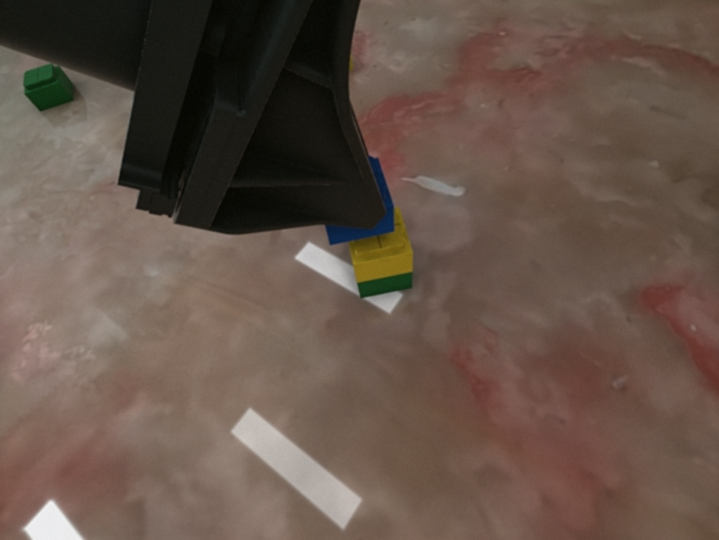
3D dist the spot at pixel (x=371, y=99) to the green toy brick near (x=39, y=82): 11.9 in
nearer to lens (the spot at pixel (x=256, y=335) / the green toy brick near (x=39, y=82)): the spot at pixel (x=256, y=335)
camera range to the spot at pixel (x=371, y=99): 13.4 in
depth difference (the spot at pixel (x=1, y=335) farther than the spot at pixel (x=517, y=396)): 2.1 in
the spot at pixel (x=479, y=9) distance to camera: 15.6 in
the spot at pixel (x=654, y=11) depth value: 14.3 in
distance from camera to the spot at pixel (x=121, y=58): 3.9 in
